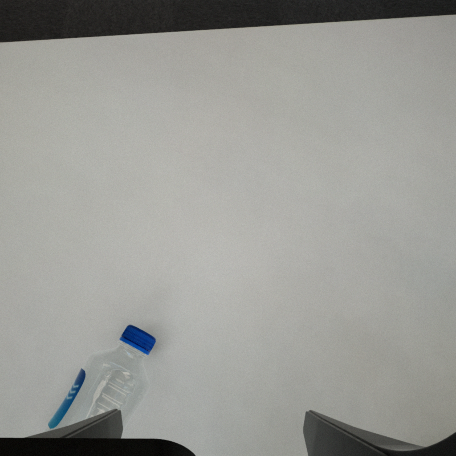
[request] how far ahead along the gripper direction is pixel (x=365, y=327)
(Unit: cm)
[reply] approx. 21.2 centimeters
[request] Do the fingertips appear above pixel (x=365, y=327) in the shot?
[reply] no
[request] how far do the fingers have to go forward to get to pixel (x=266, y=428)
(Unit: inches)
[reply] approx. 5.6 inches
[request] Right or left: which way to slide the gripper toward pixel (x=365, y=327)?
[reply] right
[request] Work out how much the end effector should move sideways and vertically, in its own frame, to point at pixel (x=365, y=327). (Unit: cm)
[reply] 15.6 centimeters to the right / 12.5 centimeters down
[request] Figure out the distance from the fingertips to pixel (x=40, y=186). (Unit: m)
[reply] approx. 0.411 meters
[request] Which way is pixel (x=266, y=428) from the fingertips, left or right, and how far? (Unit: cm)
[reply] 4.4 centimeters to the right
